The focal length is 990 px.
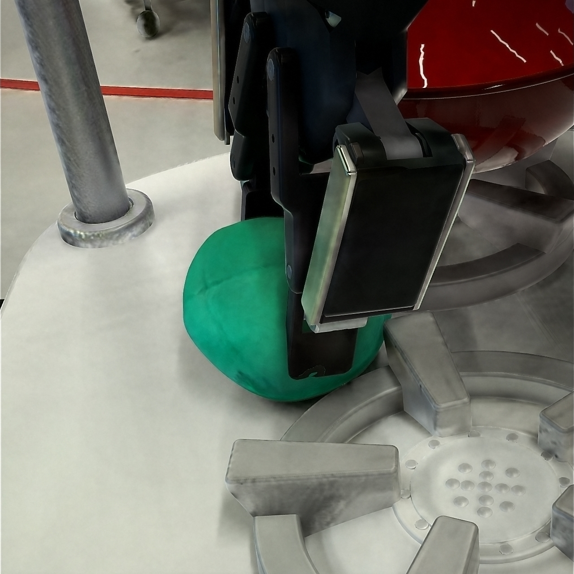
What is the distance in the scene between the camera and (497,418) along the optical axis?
11.89 inches

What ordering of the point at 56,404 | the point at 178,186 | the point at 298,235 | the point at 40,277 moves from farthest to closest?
1. the point at 178,186
2. the point at 40,277
3. the point at 56,404
4. the point at 298,235

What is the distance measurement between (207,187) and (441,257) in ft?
0.457

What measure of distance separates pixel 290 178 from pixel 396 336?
7.4 cm

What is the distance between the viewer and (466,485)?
0.898ft

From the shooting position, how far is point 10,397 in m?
0.357

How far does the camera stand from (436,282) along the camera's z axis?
364 mm

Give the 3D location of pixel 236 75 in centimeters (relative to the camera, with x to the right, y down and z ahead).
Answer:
(-1.5, -6.4, 30.0)

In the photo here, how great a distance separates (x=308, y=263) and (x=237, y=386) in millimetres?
83

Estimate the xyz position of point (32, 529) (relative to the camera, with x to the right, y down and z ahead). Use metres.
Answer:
(-0.078, 0.074, 0.301)

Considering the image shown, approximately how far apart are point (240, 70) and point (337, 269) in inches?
3.17

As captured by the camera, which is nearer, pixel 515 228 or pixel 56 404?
pixel 56 404

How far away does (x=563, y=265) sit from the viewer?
38.4 centimetres

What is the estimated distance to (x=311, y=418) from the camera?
31.0 centimetres

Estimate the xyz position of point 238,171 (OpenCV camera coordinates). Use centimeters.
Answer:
(-1.6, -3.8, 32.8)

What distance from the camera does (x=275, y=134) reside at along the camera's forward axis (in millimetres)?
268

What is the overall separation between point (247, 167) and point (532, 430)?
124 mm

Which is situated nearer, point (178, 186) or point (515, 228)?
point (515, 228)

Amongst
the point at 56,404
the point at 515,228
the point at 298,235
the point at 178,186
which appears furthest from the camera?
the point at 178,186

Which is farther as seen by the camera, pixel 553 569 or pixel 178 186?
pixel 178 186

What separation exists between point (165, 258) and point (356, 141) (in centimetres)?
21.0

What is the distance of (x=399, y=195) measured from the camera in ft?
0.762

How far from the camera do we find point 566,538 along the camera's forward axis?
0.823 ft
